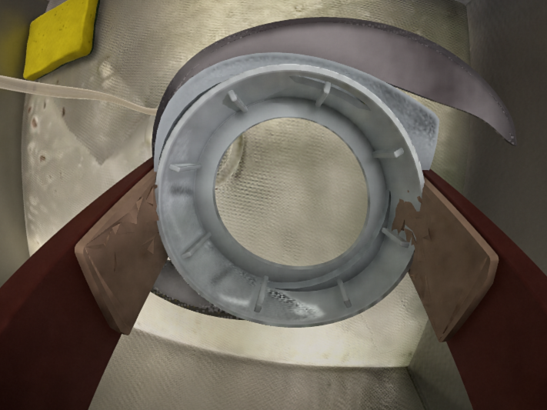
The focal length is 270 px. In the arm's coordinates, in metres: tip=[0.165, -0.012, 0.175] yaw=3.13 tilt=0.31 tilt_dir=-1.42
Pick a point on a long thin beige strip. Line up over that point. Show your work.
Long thin beige strip: pixel (41, 87)
Going straight down, the gripper lands at: (296, 163)
Gap right in the image ~ -0.106 m
Gap up in the image ~ 0.041 m
Image right, in the arm's axes = (cos(yaw), sin(yaw)) = (cos(3.13), sin(3.13)) = (-1.000, 0.012)
Image up, in the arm's axes = (-sin(yaw), cos(yaw)) = (-0.012, -1.000)
Move = gap right * image right + gap up * image up = -0.106 * (-1.000, 0.012) + 0.041 * (-0.012, -1.000) = (0.106, -0.042) m
Goal = tip + move = (0.165, -0.012) + (0.106, -0.042) = (0.271, -0.054) m
Length of the move = sqrt(0.106**2 + (-0.042)**2) = 0.114 m
Lined up to begin with (within 0.02 m)? 0.114 >= 0.02, so no
